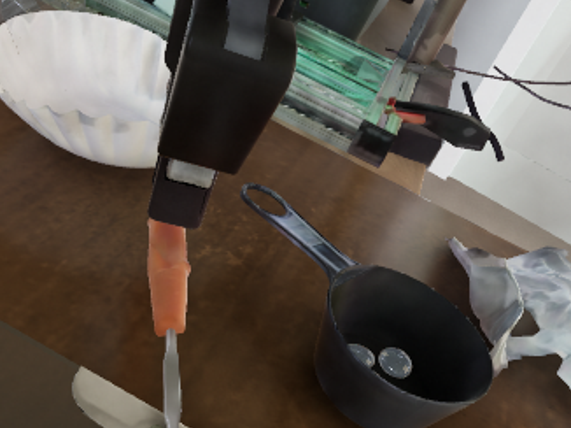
- Depth reading at the white crumpled plastic bag seen at 561,299?
- approximately 377 mm
- Estimate the true distance between the black small pan seen at 401,321 and the white coffee filter seen at 97,72.
- approximately 275 mm
- what depth is the white coffee filter seen at 97,72 at
- approximately 429 mm
- checking depth order, the black small pan seen at 401,321 or pixel 247,178 nearer the camera?
- the black small pan seen at 401,321
